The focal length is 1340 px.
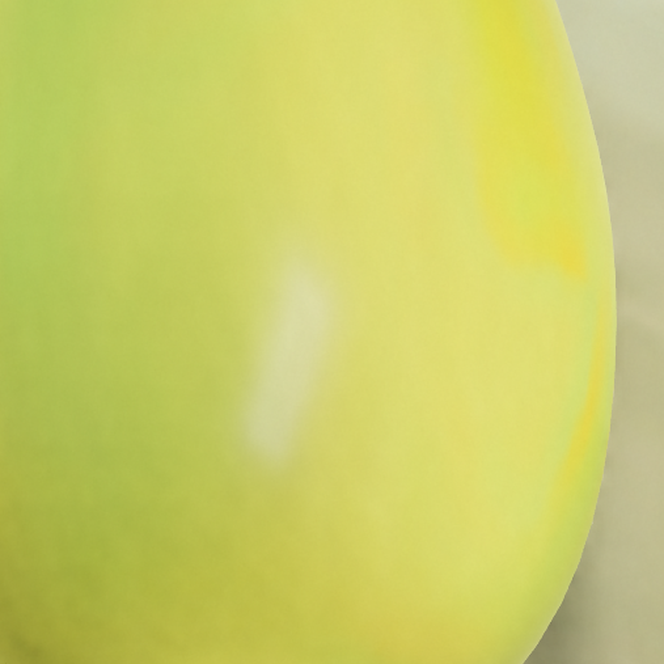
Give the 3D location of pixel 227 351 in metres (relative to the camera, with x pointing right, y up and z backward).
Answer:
(-0.007, -0.001, -0.090)

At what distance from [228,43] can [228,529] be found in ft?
0.113

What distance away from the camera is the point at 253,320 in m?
0.090

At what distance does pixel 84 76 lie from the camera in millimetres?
97

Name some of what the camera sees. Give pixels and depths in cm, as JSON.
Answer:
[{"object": "yellow papaya", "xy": [367, 190], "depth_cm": 9.4}]

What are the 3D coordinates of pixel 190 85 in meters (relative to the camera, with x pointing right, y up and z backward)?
(-0.010, 0.018, -0.095)

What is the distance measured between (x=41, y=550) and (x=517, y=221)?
0.137ft

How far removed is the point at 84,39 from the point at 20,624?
0.140 feet

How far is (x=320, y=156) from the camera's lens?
9.4cm

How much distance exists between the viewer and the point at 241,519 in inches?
3.55

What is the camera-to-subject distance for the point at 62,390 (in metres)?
0.092

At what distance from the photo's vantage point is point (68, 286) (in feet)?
0.303

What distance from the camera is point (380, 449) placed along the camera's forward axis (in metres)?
0.092

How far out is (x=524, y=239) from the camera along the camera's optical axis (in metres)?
0.100
